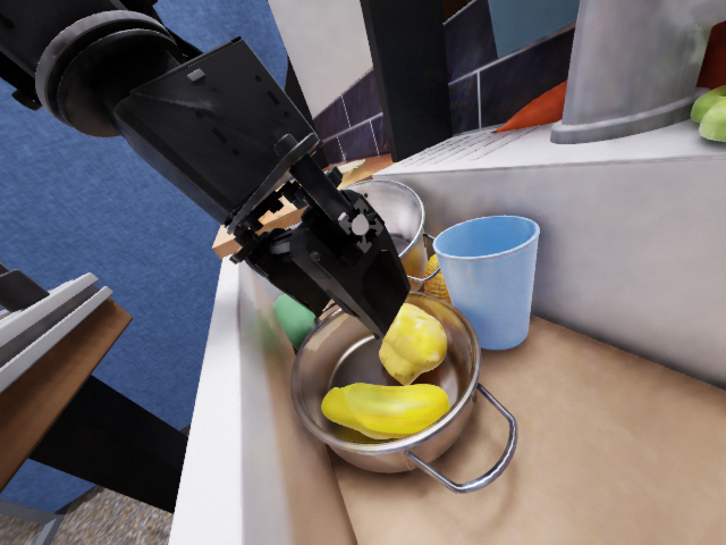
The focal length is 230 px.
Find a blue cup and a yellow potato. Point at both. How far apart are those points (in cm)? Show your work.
Blue cup: at (505, 275), depth: about 10.2 cm
Yellow potato: at (412, 328), depth: about 11.7 cm
Gap across the image: about 4.7 cm
Depth gap = 11.7 - 10.2 = 1.5 cm
Total distance = sqrt(gap across the image^2 + depth gap^2) = sqrt(4.7^2 + 1.5^2) = 4.9 cm
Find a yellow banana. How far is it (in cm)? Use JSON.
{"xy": [381, 416], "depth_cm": 9.0}
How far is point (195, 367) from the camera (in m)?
0.629
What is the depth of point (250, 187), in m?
0.073
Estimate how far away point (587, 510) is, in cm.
7.4
